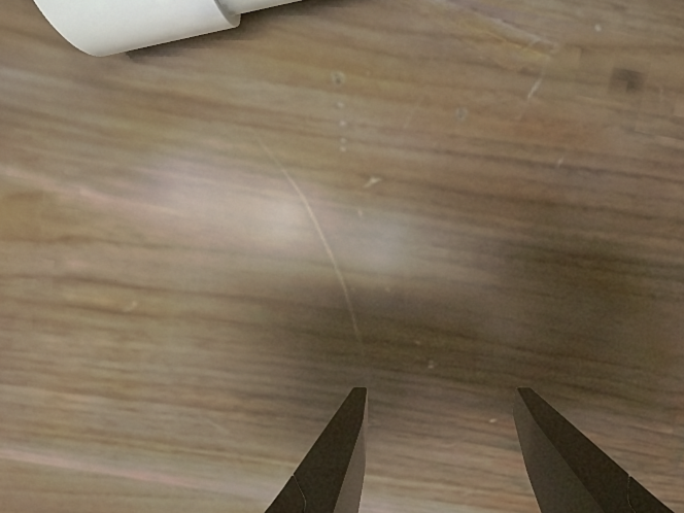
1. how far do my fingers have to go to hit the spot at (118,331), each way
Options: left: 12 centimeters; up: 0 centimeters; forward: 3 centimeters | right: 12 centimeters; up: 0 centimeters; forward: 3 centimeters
left: 12 centimeters; up: 0 centimeters; forward: 3 centimeters
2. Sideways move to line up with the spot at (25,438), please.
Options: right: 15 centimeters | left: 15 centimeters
left: 15 centimeters
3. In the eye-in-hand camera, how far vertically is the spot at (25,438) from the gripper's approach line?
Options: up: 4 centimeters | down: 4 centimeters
down: 4 centimeters
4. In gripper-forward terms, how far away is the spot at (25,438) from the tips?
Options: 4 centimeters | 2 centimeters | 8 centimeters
2 centimeters
